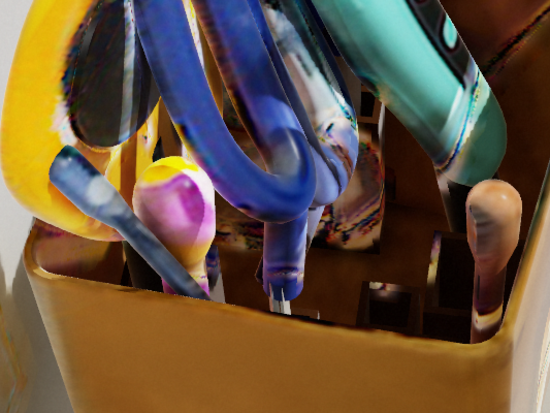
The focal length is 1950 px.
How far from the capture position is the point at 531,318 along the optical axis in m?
0.46

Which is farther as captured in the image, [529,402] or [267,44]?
[529,402]

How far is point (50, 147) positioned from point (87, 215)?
0.02 metres

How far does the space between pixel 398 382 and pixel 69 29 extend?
113 millimetres

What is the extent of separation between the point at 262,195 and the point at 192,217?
1.7cm

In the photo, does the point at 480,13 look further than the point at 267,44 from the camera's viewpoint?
Yes

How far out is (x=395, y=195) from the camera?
1.937 feet

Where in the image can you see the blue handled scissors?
(294, 131)

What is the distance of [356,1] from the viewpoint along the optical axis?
1.520 ft

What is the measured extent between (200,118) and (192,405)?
9.0 centimetres

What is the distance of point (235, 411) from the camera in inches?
18.75

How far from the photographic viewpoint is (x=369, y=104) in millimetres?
540

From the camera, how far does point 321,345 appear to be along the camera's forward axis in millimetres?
435

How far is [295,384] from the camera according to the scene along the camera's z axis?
455 mm

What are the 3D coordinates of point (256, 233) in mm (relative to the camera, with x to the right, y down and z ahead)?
(-6, 8, 590)

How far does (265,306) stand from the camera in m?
0.57

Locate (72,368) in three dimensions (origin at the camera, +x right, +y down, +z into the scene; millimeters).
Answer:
(-50, 40, 479)

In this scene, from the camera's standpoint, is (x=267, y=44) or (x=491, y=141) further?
(x=491, y=141)

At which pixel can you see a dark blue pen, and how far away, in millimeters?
(117, 215), 411 millimeters
